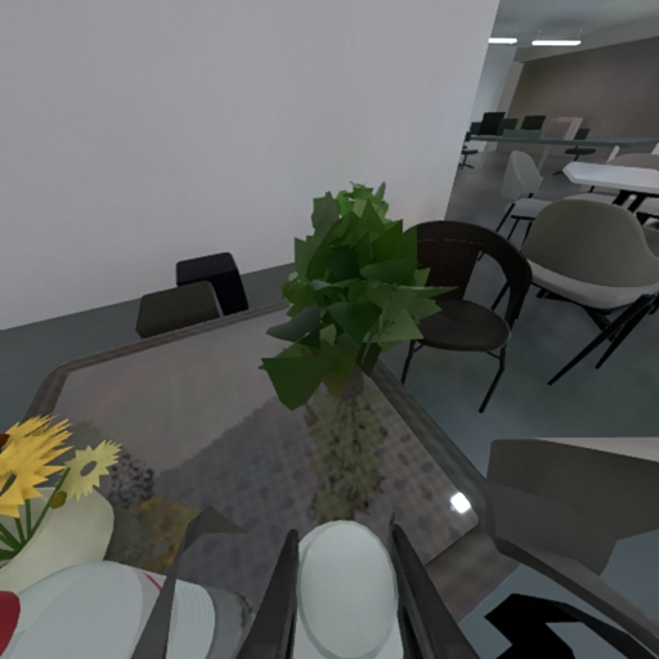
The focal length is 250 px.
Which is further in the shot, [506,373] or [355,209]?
[506,373]

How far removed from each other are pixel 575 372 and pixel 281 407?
161.8 centimetres

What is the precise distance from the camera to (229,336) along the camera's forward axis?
57.5 cm

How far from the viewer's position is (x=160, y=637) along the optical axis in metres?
0.012

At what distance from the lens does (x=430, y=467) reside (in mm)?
349

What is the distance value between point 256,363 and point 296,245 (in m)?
0.288

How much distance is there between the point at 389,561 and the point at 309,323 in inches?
5.79

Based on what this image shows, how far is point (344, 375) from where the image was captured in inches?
6.60

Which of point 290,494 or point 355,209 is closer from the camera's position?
point 290,494

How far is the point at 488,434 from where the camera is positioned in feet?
3.455

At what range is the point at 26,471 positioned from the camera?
0.717 feet

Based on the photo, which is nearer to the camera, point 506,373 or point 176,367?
point 176,367

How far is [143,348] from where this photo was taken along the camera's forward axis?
0.553m

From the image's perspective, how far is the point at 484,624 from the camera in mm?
661

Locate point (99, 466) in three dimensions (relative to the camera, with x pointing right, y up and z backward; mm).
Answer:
(-236, -141, -253)

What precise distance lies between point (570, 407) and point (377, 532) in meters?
1.353

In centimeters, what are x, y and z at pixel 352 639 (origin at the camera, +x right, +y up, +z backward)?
(0.6, -8.6, -6.9)
